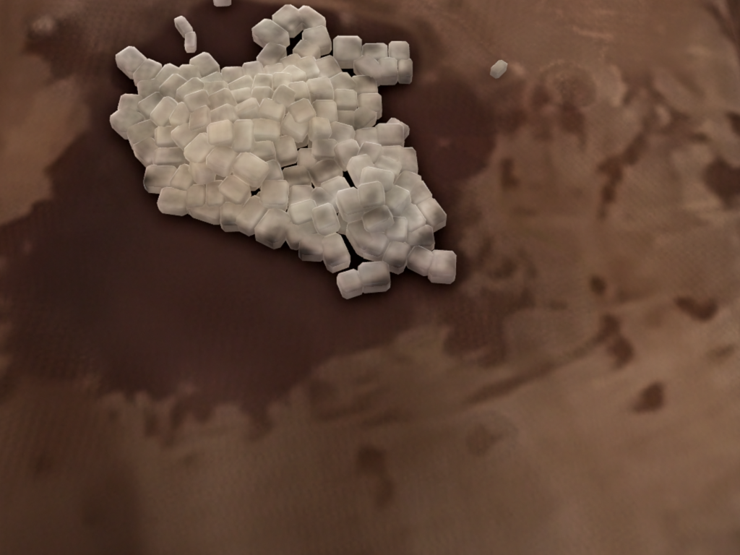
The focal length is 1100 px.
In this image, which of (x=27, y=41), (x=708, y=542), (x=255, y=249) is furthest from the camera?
(x=27, y=41)

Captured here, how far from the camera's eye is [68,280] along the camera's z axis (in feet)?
0.865

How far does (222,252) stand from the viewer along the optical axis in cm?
26.8

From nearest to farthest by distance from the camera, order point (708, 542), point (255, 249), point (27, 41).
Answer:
point (708, 542), point (255, 249), point (27, 41)

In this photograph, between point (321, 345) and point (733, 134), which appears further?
point (733, 134)

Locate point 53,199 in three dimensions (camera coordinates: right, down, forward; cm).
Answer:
(-7.9, -1.9, 27.4)

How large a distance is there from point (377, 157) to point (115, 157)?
0.067m

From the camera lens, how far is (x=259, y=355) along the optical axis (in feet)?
0.839

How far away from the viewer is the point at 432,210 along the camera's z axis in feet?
0.885

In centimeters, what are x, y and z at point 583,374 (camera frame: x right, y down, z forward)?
(4.9, 2.2, 25.5)

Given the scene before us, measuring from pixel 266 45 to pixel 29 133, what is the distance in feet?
0.214

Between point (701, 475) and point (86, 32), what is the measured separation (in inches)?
7.63

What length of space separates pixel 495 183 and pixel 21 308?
11.9 centimetres

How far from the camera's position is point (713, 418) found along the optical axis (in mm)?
251

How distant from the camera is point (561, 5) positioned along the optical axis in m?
0.307

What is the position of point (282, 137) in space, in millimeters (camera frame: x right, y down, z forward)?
(-22, -35, 276)

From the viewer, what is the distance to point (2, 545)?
234 mm

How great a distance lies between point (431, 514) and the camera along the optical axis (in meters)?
0.239

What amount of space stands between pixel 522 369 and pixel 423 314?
0.087 ft

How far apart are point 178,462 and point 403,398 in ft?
0.172

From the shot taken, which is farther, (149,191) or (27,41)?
(27,41)

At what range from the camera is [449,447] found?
246 millimetres

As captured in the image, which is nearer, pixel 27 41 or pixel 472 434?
pixel 472 434
